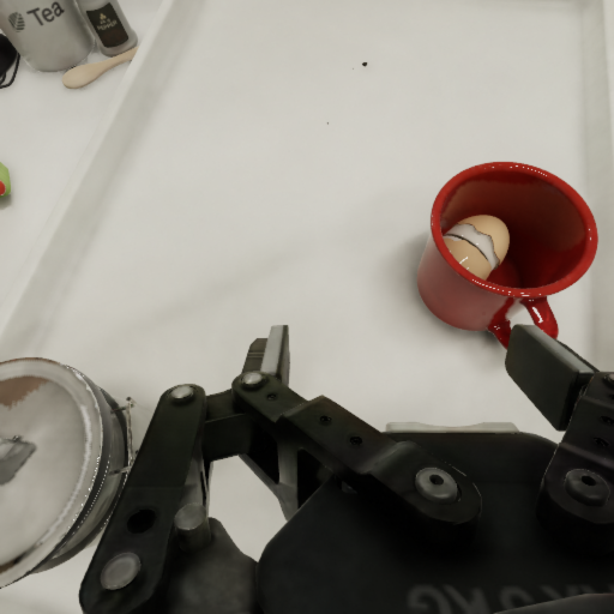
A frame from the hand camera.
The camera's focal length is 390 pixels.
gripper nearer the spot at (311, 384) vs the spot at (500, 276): the spot at (311, 384)
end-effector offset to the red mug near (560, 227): 12.0 cm right / 2.9 cm up / 9.7 cm forward
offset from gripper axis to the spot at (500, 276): 10.8 cm right / 1.6 cm down
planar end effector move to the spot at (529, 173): 9.7 cm right / 6.0 cm up
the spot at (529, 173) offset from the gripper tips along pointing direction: 10.3 cm
